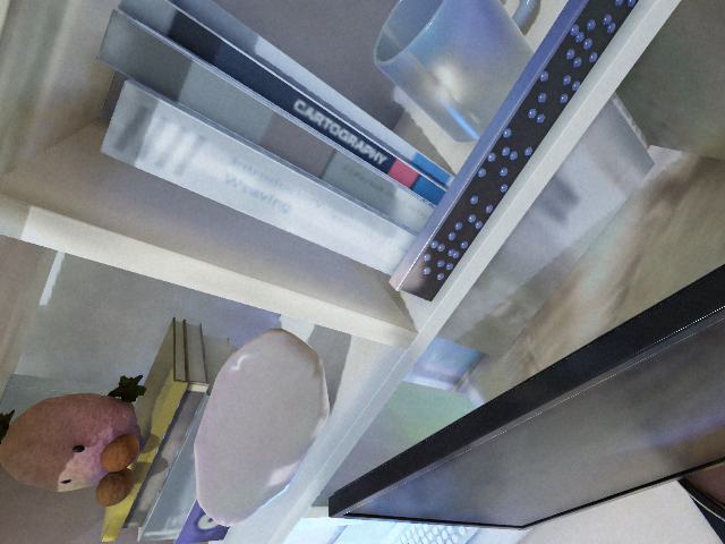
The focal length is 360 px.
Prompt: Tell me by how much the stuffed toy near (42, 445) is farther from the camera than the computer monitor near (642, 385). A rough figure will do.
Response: 3 inches.

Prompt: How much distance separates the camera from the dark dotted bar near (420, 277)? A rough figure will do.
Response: 10 inches.

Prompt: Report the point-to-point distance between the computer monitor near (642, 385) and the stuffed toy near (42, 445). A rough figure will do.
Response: 17 inches.

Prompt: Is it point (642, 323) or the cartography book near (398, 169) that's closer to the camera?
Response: Point (642, 323).

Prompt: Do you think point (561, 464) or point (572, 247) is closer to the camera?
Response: Point (561, 464).

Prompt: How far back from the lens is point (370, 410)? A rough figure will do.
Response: 12 inches.

